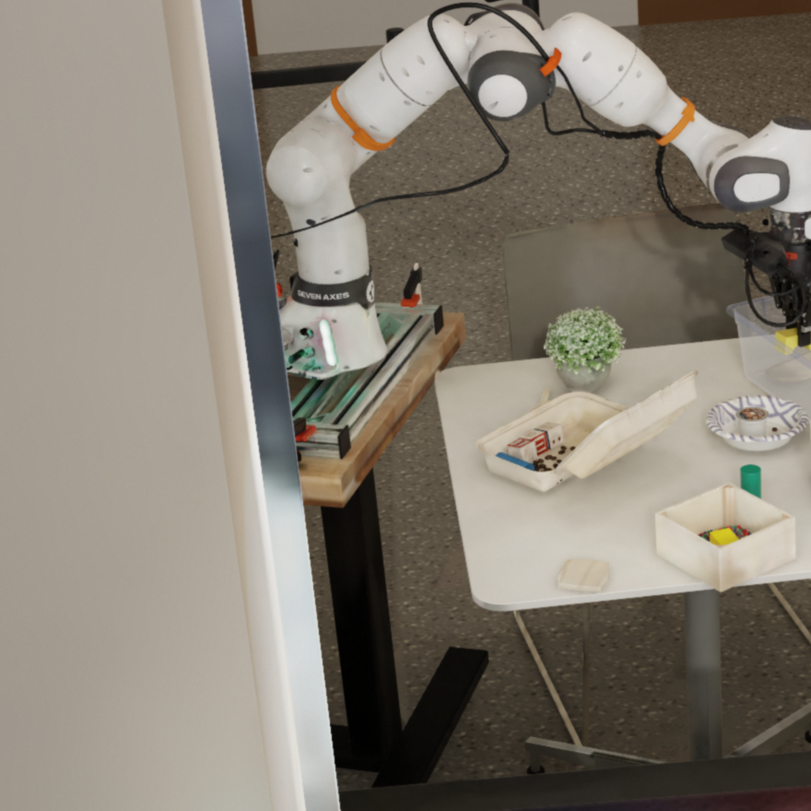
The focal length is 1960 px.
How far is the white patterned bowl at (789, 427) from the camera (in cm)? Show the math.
Actual span: about 15.0 cm
Edges: (705, 423), (808, 423)
Span in pixels = 808 - 705 = 103 px
Distance from the camera = focal length * actual span / span in pixels = 1960 * 15.0 / 103 = 285.4 cm
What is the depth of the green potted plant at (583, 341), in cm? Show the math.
Actual span: about 12.5 cm
Edges: (567, 311), (605, 380)
Span in pixels = sqrt((605 - 567)^2 + (380 - 311)^2) = 79 px
Distance from the camera = focal length * actual span / span in pixels = 1960 * 12.5 / 79 = 310.1 cm
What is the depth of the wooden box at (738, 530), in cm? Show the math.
Actual span: about 16.9 cm
Edges: (668, 560), (786, 511)
Span in pixels = sqrt((786 - 668)^2 + (560 - 511)^2) = 128 px
Distance from the camera = focal length * actual span / span in pixels = 1960 * 16.9 / 128 = 258.8 cm
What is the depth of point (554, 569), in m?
2.618
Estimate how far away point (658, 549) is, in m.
2.627
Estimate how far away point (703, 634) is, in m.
3.008
